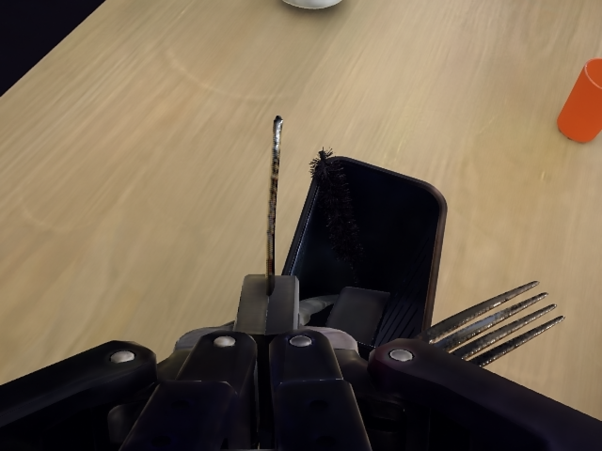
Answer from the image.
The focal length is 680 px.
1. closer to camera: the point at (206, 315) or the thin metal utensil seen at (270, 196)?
The thin metal utensil seen at (270, 196).
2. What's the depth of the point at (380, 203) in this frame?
About 329 mm.
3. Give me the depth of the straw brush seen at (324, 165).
About 302 mm.
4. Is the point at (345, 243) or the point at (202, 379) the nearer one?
The point at (202, 379).
